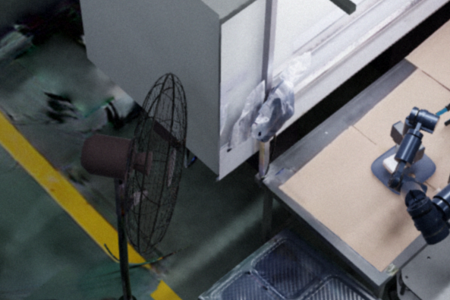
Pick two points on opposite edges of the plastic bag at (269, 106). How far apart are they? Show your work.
Actual size ≈ 46.4 cm
Edge pixels: (227, 152), (310, 62)
Apparent size = √((310 - 227)² + (152 - 62)²) = 122 px
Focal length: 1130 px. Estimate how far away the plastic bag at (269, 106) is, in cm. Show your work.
Depth = focal length · actual size / apparent size = 1130 · 46.4 / 122 = 429.8 cm
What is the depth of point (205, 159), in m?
4.539
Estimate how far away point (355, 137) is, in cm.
483.3
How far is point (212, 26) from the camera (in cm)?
386.1
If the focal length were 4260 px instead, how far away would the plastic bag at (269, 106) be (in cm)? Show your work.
Depth = focal length · actual size / apparent size = 4260 · 46.4 / 122 = 1620.2 cm
